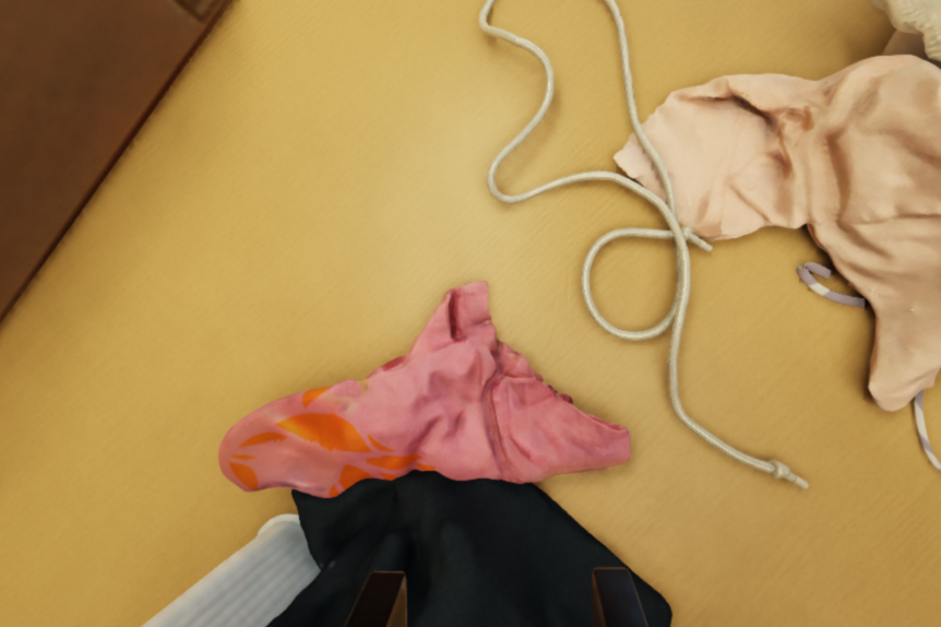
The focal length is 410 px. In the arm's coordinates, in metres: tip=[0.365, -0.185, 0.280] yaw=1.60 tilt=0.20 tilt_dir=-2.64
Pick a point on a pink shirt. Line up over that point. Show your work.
Pink shirt: pixel (528, 428)
Spot straight below the gripper: (538, 415)
Offset right in the picture: about -0.006 m
Offset up in the picture: about -0.009 m
Picture right, in the arm's axes = (cos(yaw), sin(yaw)) = (cos(1.60), sin(1.60)) = (-0.029, 1.000)
Picture up, in the arm's axes = (-sin(yaw), cos(yaw)) = (-1.000, -0.029)
Move = offset right * picture right + offset up * picture up = -0.006 * (-0.029, 1.000) + (-0.009) * (-1.000, -0.029) = (0.009, -0.006) m
New position = tip + move = (0.365, -0.185) + (0.009, -0.006) = (0.374, -0.191) m
Distance to move = sqrt(0.009^2 + (-0.006)^2) = 0.011 m
Lined up already (within 0.02 m)? 0.011 < 0.02, so yes
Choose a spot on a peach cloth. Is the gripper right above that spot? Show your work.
Peach cloth: pixel (912, 228)
Spot straight below the gripper: (538, 415)
Offset right in the picture: about 0.226 m
Offset up in the picture: about 0.117 m
Picture right, in the arm's axes = (cos(yaw), sin(yaw)) = (cos(1.60), sin(1.60)) = (-0.029, 1.000)
Picture up, in the arm's axes = (-sin(yaw), cos(yaw)) = (-1.000, -0.029)
Move = offset right * picture right + offset up * picture up = 0.226 * (-0.029, 1.000) + 0.117 * (-1.000, -0.029) = (-0.124, 0.223) m
New position = tip + move = (0.365, -0.185) + (-0.124, 0.223) = (0.241, 0.038) m
Distance to move = sqrt((-0.124)^2 + 0.223^2) = 0.255 m
Lined up (within 0.02 m)? 0.255 >= 0.02, so no
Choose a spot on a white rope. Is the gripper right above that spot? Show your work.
White rope: pixel (782, 471)
Spot straight below the gripper: (538, 415)
Offset right in the picture: about 0.162 m
Offset up in the picture: about -0.035 m
Picture right, in the arm's axes = (cos(yaw), sin(yaw)) = (cos(1.60), sin(1.60)) = (-0.029, 1.000)
Picture up, in the arm's axes = (-sin(yaw), cos(yaw)) = (-1.000, -0.029)
Move = offset right * picture right + offset up * picture up = 0.162 * (-0.029, 1.000) + (-0.035) * (-1.000, -0.029) = (0.030, 0.163) m
New position = tip + move = (0.365, -0.185) + (0.030, 0.163) = (0.395, -0.022) m
Distance to move = sqrt(0.030^2 + 0.163^2) = 0.166 m
Lined up (within 0.02 m)? 0.166 >= 0.02, so no
